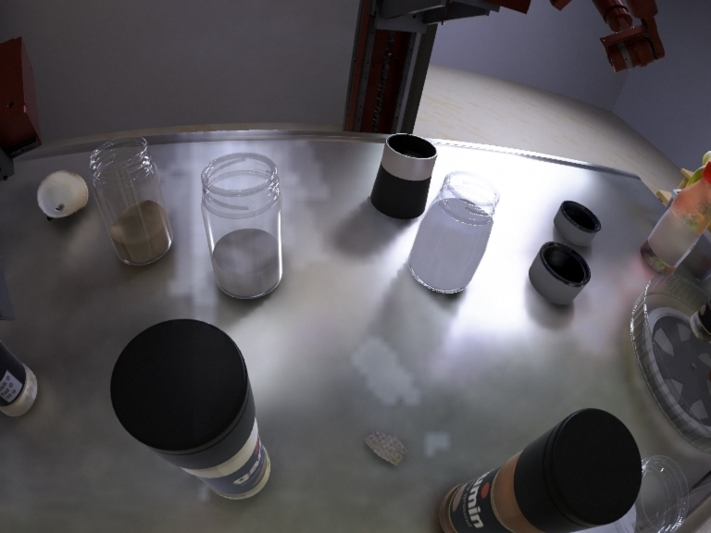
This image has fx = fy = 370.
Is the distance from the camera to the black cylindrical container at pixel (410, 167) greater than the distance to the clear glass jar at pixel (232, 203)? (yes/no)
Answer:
yes
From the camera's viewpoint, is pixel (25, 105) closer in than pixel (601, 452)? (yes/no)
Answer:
no
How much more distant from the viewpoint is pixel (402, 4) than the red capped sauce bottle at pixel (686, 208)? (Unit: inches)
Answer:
It's 12.6 in deeper.
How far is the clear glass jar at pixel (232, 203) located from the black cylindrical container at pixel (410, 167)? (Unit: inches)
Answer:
I get 6.5 in.
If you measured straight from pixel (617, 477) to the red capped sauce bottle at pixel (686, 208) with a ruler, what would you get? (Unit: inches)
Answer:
14.9 in
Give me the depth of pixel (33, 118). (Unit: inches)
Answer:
Somewhere near 6.3 in.
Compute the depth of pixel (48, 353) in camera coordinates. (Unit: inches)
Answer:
7.5 in.
